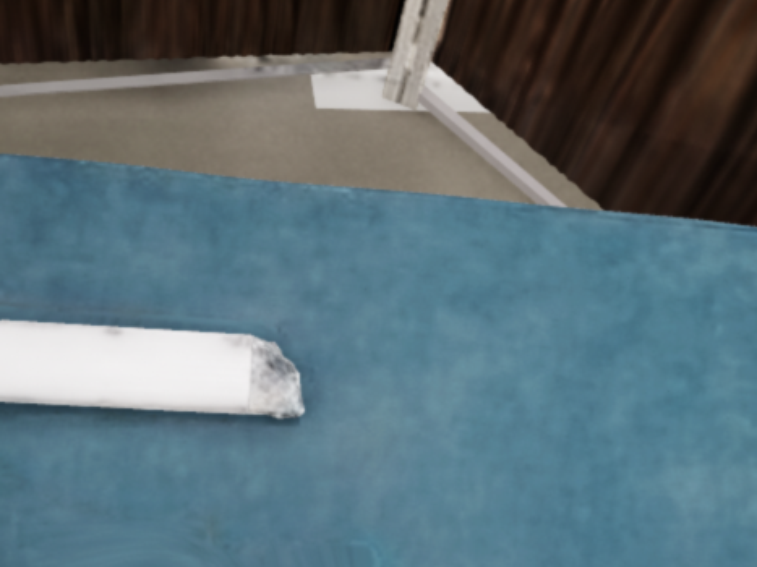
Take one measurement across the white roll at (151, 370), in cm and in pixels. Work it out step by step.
Physical size ≈ 5.5 cm
Endpoints: (149, 409), (154, 329)
Apparent size = √((154 - 149)² + (409 - 329)²) = 80 px
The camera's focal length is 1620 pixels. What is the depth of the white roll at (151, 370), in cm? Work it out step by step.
Depth = focal length · physical size / apparent size = 1620 · 5.5 / 80 = 111.4 cm
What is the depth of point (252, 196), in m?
1.186
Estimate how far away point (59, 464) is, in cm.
108.0
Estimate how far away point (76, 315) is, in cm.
112.3
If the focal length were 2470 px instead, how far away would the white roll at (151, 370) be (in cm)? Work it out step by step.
Depth = focal length · physical size / apparent size = 2470 · 5.5 / 80 = 169.8 cm
